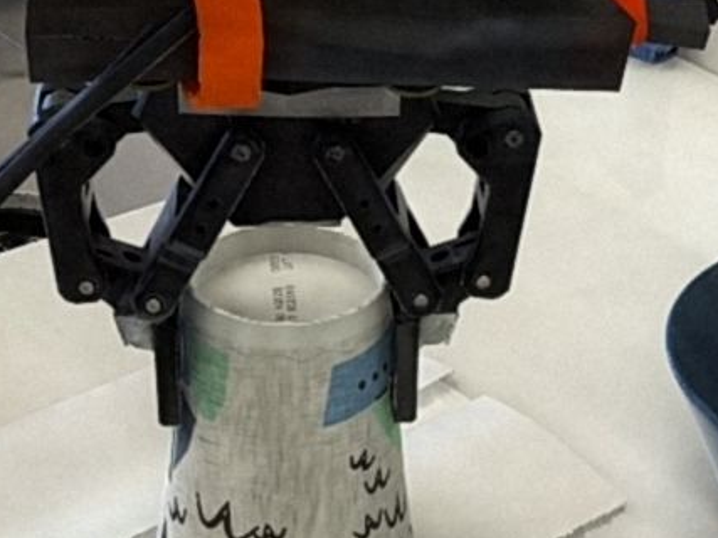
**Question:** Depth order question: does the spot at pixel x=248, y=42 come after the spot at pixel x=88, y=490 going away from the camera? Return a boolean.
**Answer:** false

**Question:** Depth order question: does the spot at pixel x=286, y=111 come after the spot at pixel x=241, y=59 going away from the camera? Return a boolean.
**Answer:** true

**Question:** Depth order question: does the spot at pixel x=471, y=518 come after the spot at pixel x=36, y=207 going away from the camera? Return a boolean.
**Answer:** false

